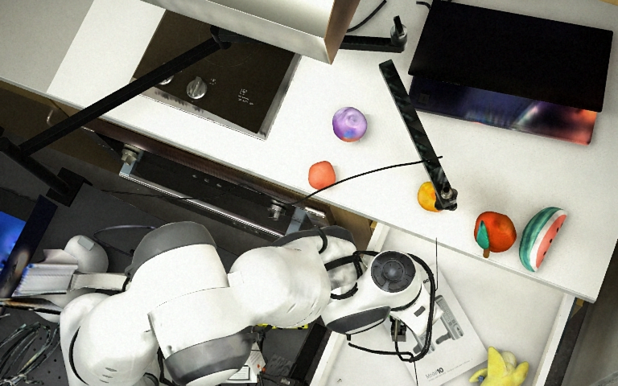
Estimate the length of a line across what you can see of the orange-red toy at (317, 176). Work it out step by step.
Real size ≈ 5.2 cm
Edges: (308, 180), (333, 169)
Size in the image = √((333 - 308)² + (180 - 169)²) = 27 px
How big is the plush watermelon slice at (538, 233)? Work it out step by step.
Real size ≈ 11.9 cm
Edges: (522, 264), (554, 206)
Size in the image = √((554 - 522)² + (264 - 206)²) = 66 px
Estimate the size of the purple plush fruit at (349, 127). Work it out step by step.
Real size ≈ 6.6 cm
Edges: (349, 107), (349, 142)
Size in the image = 142 - 107 = 35 px
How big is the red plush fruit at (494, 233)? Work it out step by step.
Real size ≈ 7.6 cm
Edges: (486, 211), (502, 251)
Size in the image = √((502 - 486)² + (251 - 211)²) = 43 px
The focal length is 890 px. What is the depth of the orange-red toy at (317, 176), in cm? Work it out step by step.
Depth = focal length · real size / size in the image = 890 · 5.2 / 27 = 171.4 cm
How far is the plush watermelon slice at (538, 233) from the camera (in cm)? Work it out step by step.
Depth = focal length · real size / size in the image = 890 · 11.9 / 66 = 160.5 cm
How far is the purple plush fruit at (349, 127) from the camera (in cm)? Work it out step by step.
Depth = focal length · real size / size in the image = 890 · 6.6 / 35 = 167.8 cm
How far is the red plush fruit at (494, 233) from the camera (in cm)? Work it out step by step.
Depth = focal length · real size / size in the image = 890 · 7.6 / 43 = 157.3 cm
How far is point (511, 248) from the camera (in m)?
1.619
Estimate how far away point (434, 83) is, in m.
1.712
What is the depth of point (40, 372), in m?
1.799
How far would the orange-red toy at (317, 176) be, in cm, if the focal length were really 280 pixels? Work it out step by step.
Depth = focal length · real size / size in the image = 280 · 5.2 / 27 = 53.9 cm
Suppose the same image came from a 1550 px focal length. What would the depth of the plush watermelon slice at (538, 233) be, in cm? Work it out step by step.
Depth = focal length · real size / size in the image = 1550 · 11.9 / 66 = 279.5 cm
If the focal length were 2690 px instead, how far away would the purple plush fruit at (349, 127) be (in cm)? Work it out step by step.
Depth = focal length · real size / size in the image = 2690 · 6.6 / 35 = 507.3 cm
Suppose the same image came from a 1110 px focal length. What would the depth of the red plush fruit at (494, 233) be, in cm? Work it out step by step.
Depth = focal length · real size / size in the image = 1110 · 7.6 / 43 = 196.2 cm
